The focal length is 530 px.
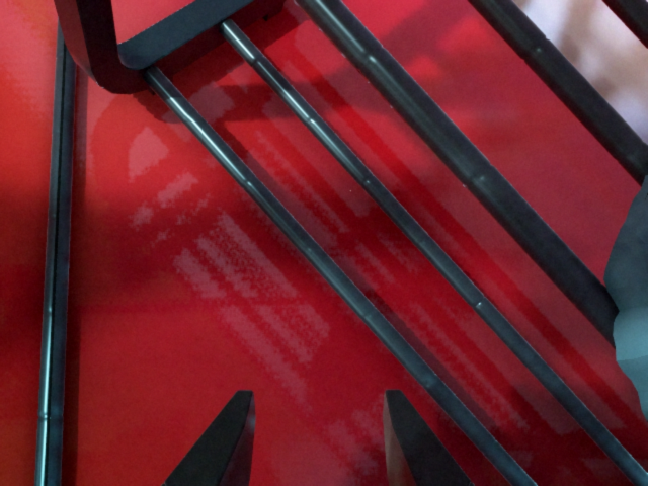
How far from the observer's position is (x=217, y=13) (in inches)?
12.55

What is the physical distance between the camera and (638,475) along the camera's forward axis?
31.2 centimetres

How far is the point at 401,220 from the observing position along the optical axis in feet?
1.043

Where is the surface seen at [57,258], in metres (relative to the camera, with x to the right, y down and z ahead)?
(-0.137, 0.008, 0.271)

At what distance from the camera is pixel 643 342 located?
0.148m

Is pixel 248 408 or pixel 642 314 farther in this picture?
pixel 642 314

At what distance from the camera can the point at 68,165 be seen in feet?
0.947

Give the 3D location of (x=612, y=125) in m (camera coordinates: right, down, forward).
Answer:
(0.101, -0.041, 0.185)

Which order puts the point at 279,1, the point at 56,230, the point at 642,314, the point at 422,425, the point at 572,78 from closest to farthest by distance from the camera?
the point at 422,425 < the point at 642,314 < the point at 572,78 < the point at 56,230 < the point at 279,1

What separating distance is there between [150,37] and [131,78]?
0.029 m

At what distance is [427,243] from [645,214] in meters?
0.158

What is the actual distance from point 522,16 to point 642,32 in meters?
0.064

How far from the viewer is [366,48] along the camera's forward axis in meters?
0.162

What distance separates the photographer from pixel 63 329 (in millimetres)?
264

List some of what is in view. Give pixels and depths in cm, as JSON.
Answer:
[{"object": "black metal rack", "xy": [188, 27], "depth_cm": 31.0}, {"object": "black metal rod", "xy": [50, 391], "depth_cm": 25.2}]

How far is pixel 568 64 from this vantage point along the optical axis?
186 mm

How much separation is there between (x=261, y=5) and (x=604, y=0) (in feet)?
0.685
